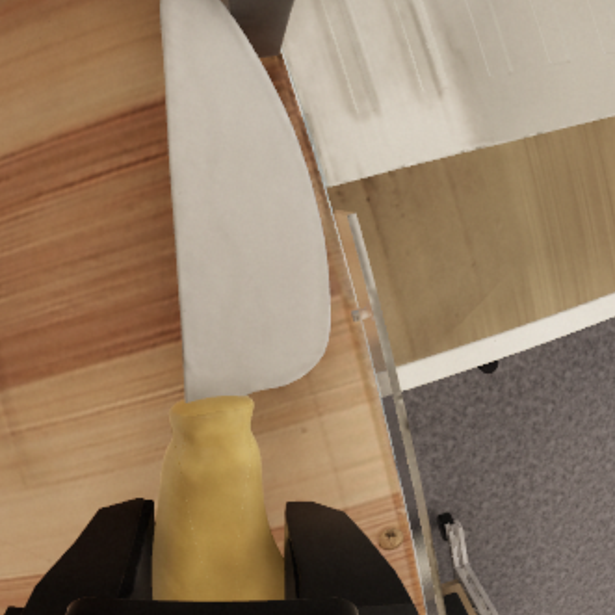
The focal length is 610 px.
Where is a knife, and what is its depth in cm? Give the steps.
Location: (220, 106)
Edges: (178, 289), (328, 291)
Apparent size = sqrt((328 - 178)^2 + (291 - 289)^2) = 150 px
Real size: about 2.7 cm
Depth = focal length * real size / apparent size = 610 * 2.7 / 150 = 11.0 cm
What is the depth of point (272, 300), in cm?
10.9
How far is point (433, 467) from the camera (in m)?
0.80
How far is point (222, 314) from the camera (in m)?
0.11
